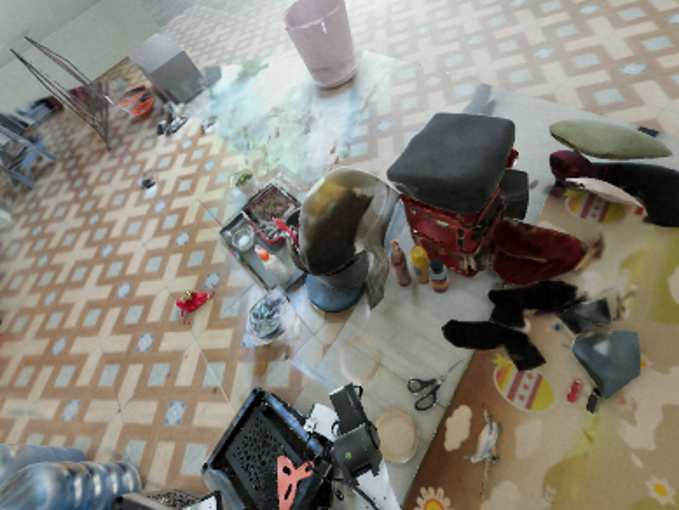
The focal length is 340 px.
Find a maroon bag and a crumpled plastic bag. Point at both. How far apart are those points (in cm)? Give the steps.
Maroon bag: at (526, 264), depth ≈ 111.2 cm
Crumpled plastic bag: at (269, 322), depth ≈ 126.3 cm
Offset in the image plane ≈ 90.9 cm
Depth offset = 126.3 - 111.2 = 15.1 cm
Straight-line distance = √(offset in the image plane² + depth offset²) = √(90.9² + 15.1²) = 92.1 cm
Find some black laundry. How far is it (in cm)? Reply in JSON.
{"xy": [566, 297], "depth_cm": 107.7}
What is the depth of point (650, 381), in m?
0.925
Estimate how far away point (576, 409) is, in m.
0.942
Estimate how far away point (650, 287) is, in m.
1.044
